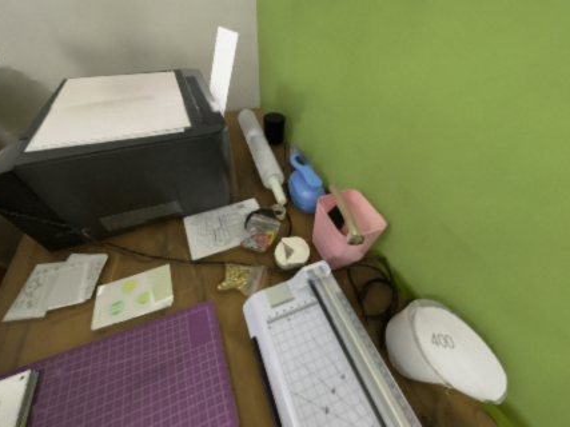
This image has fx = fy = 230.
> Find the real distance, not the image one, between the white tapered container at pixel <426, 356> and the white paper sheets at pixel <104, 95>.
[a] 66 centimeters [b] 35 centimeters
[a]
> Determine whether the white paper trimmer at pixel <323, 366> is positioned at a distance of less than 47 centimeters from the camera.
[a] Yes [b] No
[a]
> Work out how far the white tapered container at pixel <426, 356> is from the camera's viewpoint.
[a] 14 centimeters [b] 23 centimeters
[b]
> The black printer at pixel <122, 194> closer than 20 centimeters to the lens?
[a] Yes [b] No
[b]
> what is distance of the white paper sheets at pixel <104, 95> to the camera
[a] 19 centimeters [b] 45 centimeters [c] 29 centimeters
[b]
> What's the z-distance of pixel <250, 320> from the camera?
[a] 74 centimeters [b] 30 centimeters [c] 47 centimeters [d] 116 centimeters
[b]
> How far away does pixel <192, 122> sit from the point where this was shot?
[a] 40 centimeters [b] 67 centimeters
[a]
